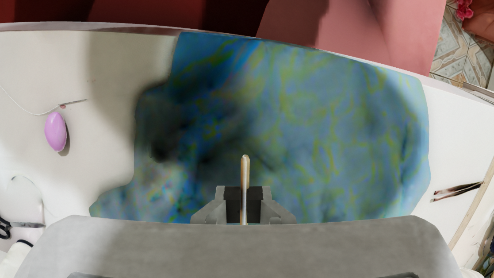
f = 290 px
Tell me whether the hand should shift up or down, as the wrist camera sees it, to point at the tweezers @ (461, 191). down
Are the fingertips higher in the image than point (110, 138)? no
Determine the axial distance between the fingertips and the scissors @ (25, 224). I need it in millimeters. 63
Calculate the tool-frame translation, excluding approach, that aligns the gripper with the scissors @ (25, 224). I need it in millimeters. 280 left; 112 down
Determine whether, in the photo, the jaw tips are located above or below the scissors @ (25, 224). above
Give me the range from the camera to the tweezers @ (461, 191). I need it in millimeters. 277
